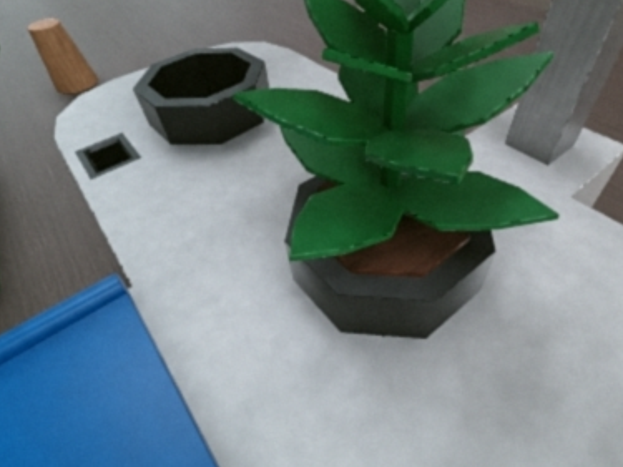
How much farther away does the octagonal black holder near column 206, row 108 sit than the potted plant near column 412, row 221 in inches? Answer in a sentence. Answer: Depth difference is 1.8 inches.
More than 20 inches between the camera and the wooden plug near column 55, row 44? Yes or no? Answer: no
What's the depth to the surface at column 188, row 294 in inches? Tell me briefly. Answer: 3.9 inches.
Along the viewing direction, how far away is the surface at column 245, row 15 in inches? Tell me briefly. Answer: Close to 16.1 inches.
The wooden plug near column 55, row 44 to the octagonal black holder near column 206, row 108, how far in inches? Tell me briefly. Answer: Straight line: 9.7 inches.
